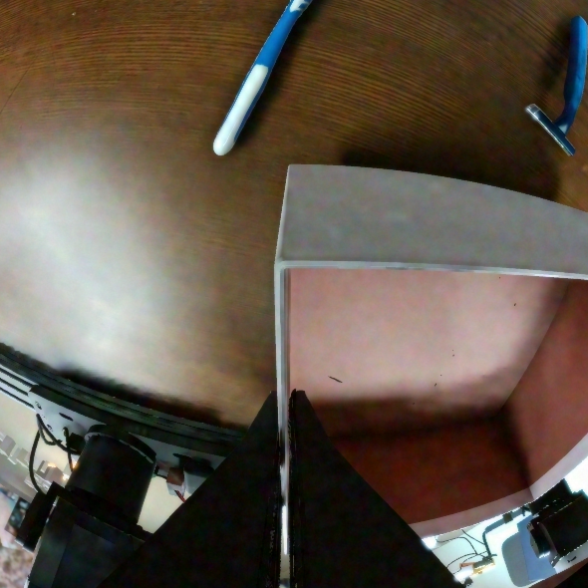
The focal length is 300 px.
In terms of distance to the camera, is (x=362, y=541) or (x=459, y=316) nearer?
(x=362, y=541)

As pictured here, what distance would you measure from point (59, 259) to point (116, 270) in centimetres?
5.0

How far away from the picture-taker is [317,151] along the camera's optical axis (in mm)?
132

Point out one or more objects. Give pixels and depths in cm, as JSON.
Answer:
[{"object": "blue disposable razor", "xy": [567, 114], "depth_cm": 9.3}]

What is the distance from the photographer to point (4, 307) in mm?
174

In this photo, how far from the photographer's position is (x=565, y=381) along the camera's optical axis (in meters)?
0.135

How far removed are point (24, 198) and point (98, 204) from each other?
0.230 feet

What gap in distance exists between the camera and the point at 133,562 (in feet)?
0.074

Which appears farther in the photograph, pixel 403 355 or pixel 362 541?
pixel 403 355

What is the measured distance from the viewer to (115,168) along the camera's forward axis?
5.19 inches

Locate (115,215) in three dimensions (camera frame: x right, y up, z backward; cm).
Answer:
(-10.2, 4.5, -14.4)

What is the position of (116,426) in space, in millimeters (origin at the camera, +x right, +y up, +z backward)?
(-138, -102, -185)

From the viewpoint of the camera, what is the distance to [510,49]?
0.309ft

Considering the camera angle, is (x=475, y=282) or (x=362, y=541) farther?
(x=475, y=282)

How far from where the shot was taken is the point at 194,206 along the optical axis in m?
0.144

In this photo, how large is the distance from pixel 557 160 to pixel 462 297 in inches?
4.64

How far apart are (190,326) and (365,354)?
10.8 centimetres

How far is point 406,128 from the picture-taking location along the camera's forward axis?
4.89 inches
